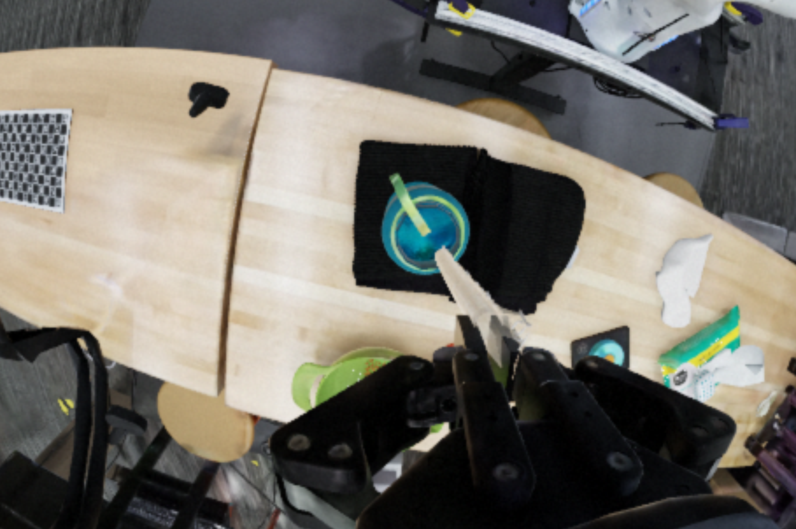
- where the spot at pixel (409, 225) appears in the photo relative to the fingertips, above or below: above
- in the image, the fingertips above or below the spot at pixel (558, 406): above
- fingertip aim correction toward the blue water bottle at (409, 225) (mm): left: 29, up: 2
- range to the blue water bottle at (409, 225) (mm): 456
